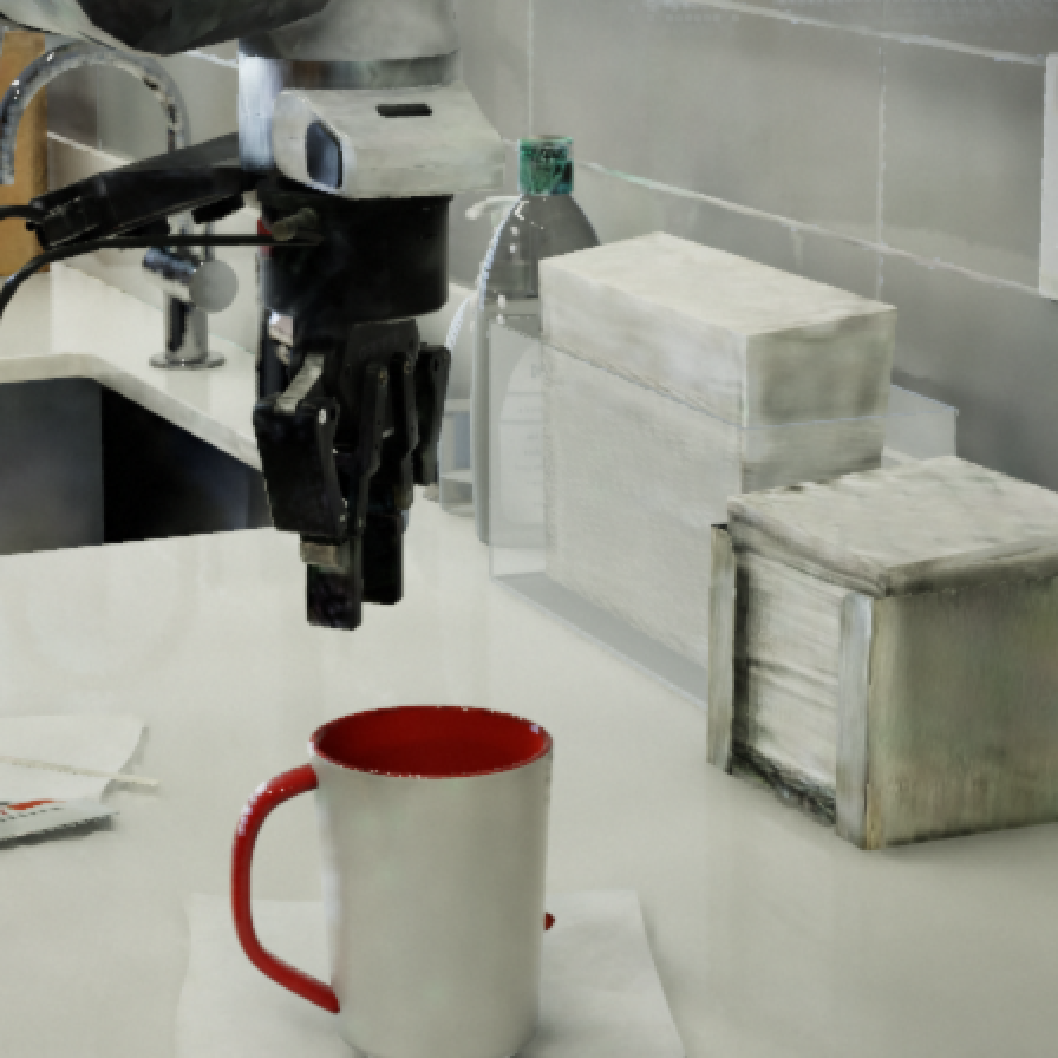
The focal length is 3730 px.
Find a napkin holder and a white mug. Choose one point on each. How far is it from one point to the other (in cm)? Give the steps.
Napkin holder: at (964, 709), depth ≈ 157.7 cm
White mug: at (414, 886), depth ≈ 131.6 cm
Gap in the image plane ≈ 25.0 cm
Depth gap = 157.7 - 131.6 = 26.1 cm
Total distance = √(gap in the image plane² + depth gap²) = √(25.0² + 26.1²) = 36.1 cm
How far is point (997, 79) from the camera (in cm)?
175.0
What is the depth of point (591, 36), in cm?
214.5
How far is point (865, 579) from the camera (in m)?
1.575
